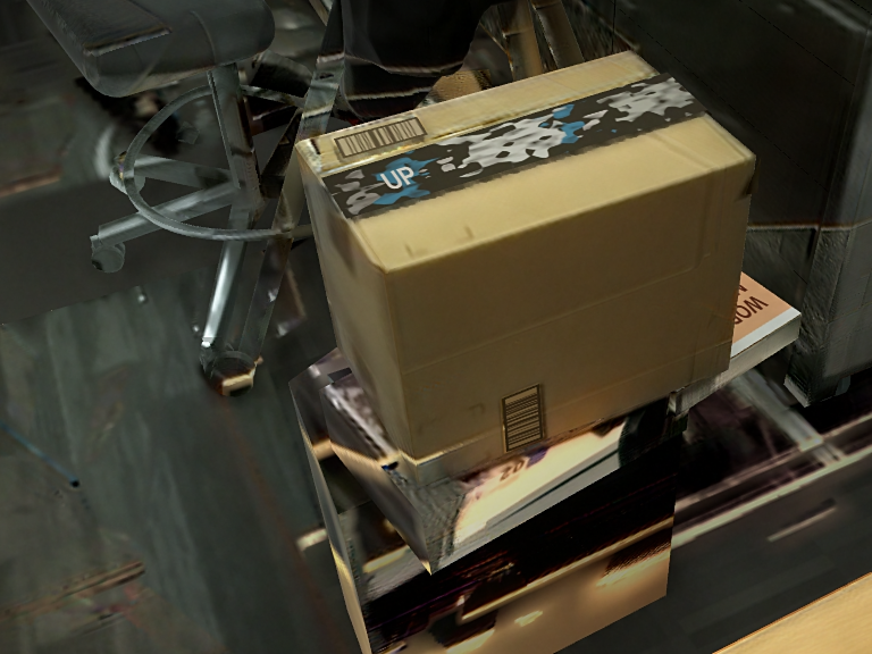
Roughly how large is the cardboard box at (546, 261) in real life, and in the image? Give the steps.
Physical size: about 39.1 cm
Opposite edges: (332, 321), (749, 206)
Size in the image = sqrt((749 - 332)^2 + (321 - 206)^2) = 433 px
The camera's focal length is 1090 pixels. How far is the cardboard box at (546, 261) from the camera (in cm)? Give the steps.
Distance = focal length * physical size / size in the image = 1090 * 39.1 / 433 = 98.4 cm
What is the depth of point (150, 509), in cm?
170.2
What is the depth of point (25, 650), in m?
1.53
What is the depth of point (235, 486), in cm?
172.4
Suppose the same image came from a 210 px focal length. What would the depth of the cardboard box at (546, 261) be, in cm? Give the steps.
Distance = focal length * physical size / size in the image = 210 * 39.1 / 433 = 19.0 cm
